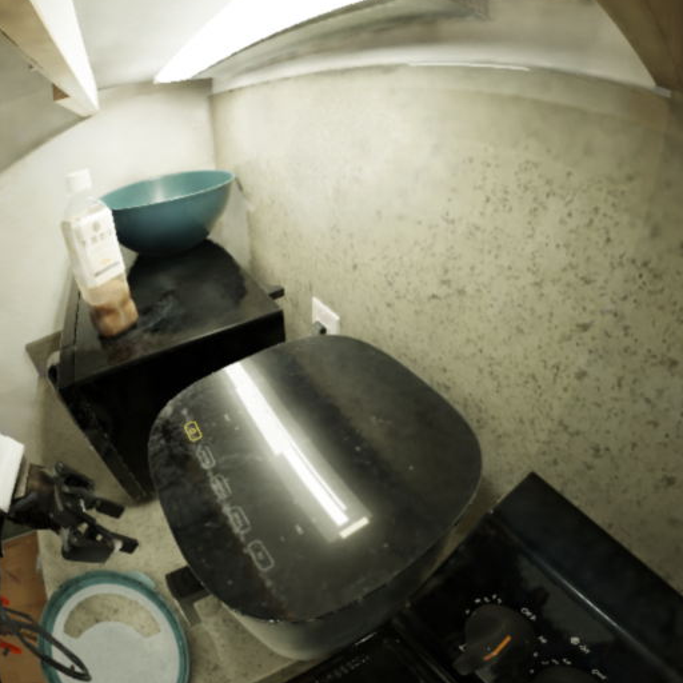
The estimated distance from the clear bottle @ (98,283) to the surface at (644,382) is 53.6 cm.
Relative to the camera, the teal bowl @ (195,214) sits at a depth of 55.5 cm.
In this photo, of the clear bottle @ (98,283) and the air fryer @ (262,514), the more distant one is the clear bottle.
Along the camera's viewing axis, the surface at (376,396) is 32.5 cm out.
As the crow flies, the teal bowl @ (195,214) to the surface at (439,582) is 60.9 cm.
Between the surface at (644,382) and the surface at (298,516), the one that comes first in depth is the surface at (644,382).
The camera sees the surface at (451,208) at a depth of 27.3 cm.
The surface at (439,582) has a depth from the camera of 21.9 cm.
